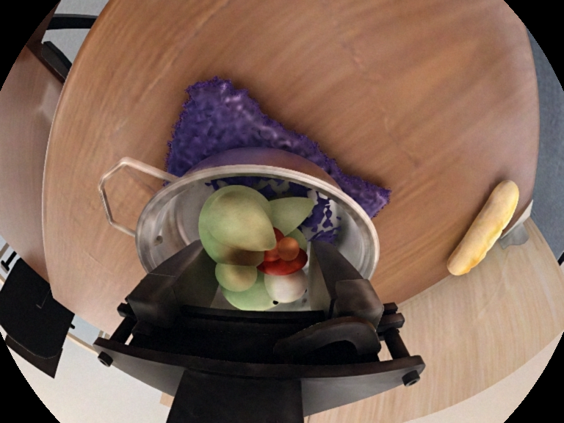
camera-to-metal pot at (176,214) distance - 9.8 cm
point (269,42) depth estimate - 6.4 cm
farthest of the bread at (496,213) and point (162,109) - the bread at (496,213)
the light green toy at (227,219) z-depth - 6.0 cm
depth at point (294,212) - 8.0 cm
